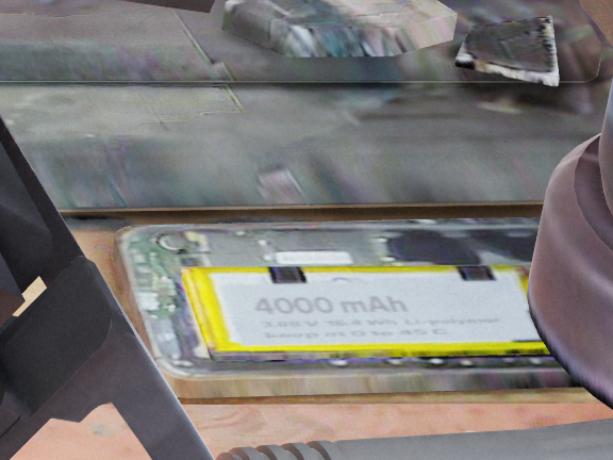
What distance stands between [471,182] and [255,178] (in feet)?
0.213

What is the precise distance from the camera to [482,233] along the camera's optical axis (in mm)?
733

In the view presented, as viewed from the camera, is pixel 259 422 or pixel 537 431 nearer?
pixel 537 431

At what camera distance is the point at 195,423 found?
0.635m

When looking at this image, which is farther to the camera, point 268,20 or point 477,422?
point 268,20

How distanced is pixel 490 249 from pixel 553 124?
0.056 metres

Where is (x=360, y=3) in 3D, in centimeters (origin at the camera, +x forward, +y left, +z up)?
(76.6, -1.6, 6.6)

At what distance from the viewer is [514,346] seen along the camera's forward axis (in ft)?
2.218

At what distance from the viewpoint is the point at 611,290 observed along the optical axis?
0.413m

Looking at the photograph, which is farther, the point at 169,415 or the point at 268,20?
the point at 268,20

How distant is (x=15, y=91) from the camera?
0.733m

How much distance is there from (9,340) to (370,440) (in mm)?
140

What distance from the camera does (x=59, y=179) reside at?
28.07 inches

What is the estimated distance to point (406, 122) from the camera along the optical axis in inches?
29.50

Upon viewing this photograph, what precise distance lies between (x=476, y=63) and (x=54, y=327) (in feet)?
1.052

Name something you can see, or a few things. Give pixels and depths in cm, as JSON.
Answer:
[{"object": "dark grey flat fragment", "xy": [536, 40], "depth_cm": 77.6}]

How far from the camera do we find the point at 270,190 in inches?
28.88

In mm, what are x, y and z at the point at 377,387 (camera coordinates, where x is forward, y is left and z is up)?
(660, -18, -39)
